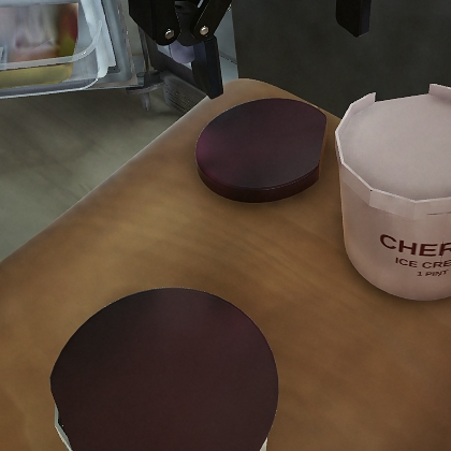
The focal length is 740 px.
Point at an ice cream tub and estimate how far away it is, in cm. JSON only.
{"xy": [444, 175], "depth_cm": 38.4}
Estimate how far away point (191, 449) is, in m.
0.281
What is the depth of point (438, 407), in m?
0.392
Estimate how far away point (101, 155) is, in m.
1.444
